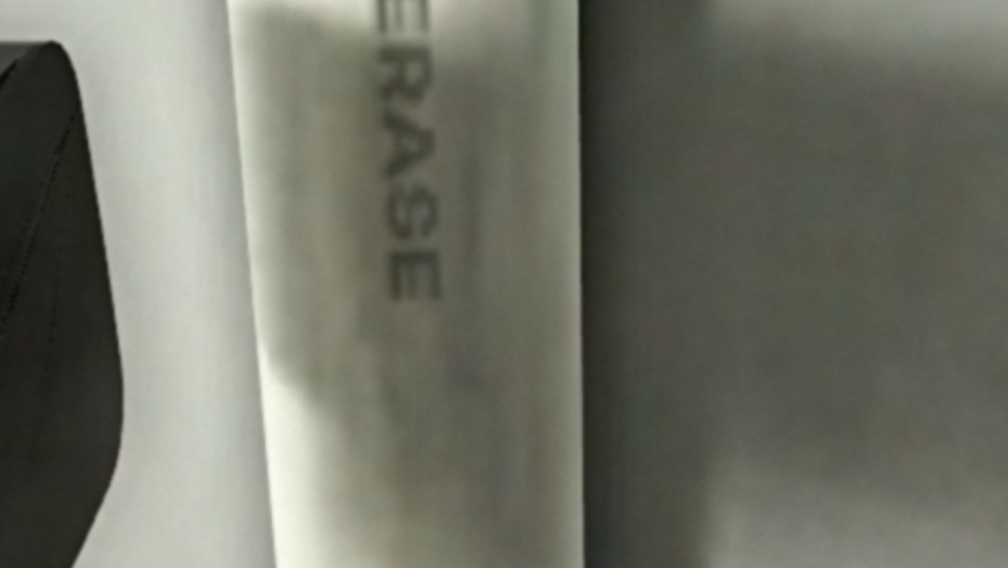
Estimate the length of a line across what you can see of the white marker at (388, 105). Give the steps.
Physical size: about 1.8 cm
Edge pixels: (237, 108), (578, 102)
Size in the image = sqrt((578 - 237)^2 + (108 - 102)^2) = 341 px
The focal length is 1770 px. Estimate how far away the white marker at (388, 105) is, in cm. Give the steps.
Distance = focal length * physical size / size in the image = 1770 * 1.8 / 341 = 9.3 cm
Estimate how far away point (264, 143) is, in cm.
9.2
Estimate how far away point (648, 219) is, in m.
0.110
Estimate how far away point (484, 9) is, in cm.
8.7
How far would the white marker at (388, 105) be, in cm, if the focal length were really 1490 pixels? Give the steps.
Distance = focal length * physical size / size in the image = 1490 * 1.8 / 341 = 7.9 cm
